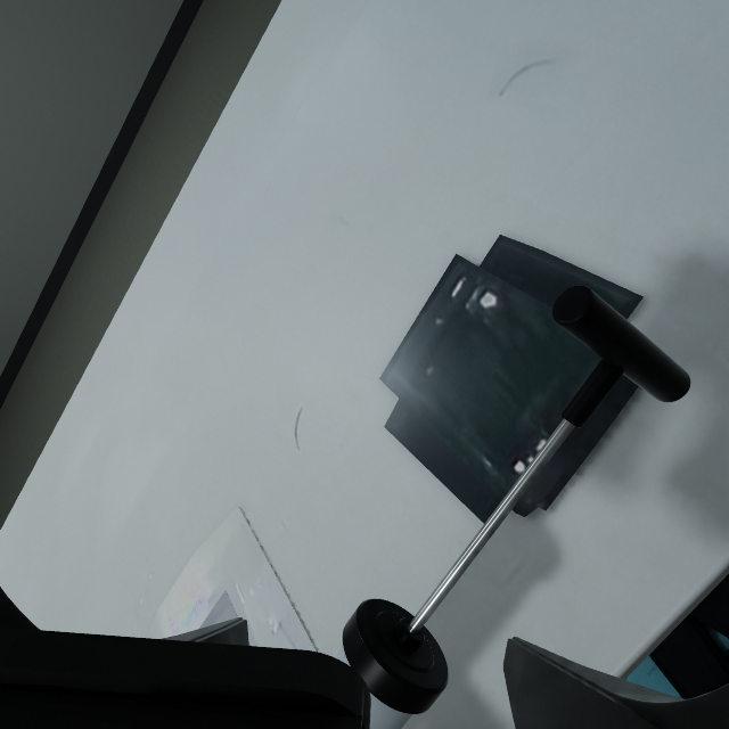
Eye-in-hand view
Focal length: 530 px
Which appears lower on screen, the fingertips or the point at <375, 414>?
The fingertips.

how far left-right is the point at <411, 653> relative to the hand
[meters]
Right by 0.013 m.

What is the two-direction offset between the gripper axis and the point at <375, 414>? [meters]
Left by 0.009 m and down by 0.052 m.

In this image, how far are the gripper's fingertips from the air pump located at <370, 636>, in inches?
2.1 in.

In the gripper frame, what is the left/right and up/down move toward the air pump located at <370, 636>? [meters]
Left by 0.003 m and down by 0.040 m.

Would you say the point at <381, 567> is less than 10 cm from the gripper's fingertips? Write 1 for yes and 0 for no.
0

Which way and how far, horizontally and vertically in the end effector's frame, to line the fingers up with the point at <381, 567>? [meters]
Left by 0.002 m and down by 0.127 m.

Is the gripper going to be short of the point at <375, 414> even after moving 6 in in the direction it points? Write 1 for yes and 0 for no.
1

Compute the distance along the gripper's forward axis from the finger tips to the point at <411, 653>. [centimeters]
3.6 cm.

